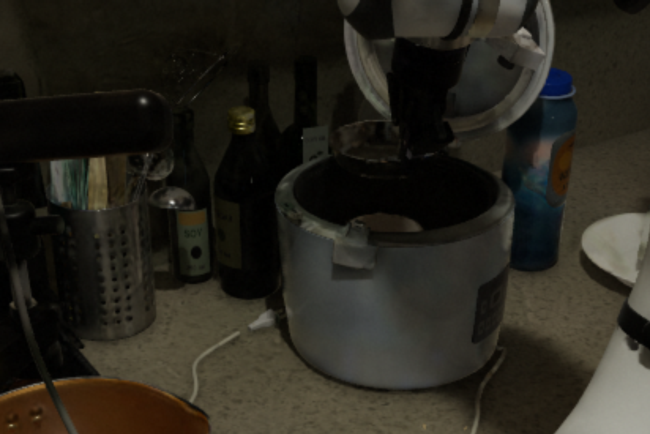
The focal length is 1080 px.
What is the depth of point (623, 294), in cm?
148.9
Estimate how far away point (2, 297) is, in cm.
128.1
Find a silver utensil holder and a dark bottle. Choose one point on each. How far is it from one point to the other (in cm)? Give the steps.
Silver utensil holder: pixel (141, 305), depth ≈ 133.7 cm
Dark bottle: pixel (240, 262), depth ≈ 140.1 cm
Offset across the image ≈ 12.6 cm
Depth offset = 140.1 - 133.7 = 6.4 cm
Total distance = √(offset across the image² + depth offset²) = √(12.6² + 6.4²) = 14.1 cm
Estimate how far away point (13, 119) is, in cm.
52.5
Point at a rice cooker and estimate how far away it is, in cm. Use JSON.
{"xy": [433, 278], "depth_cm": 117.2}
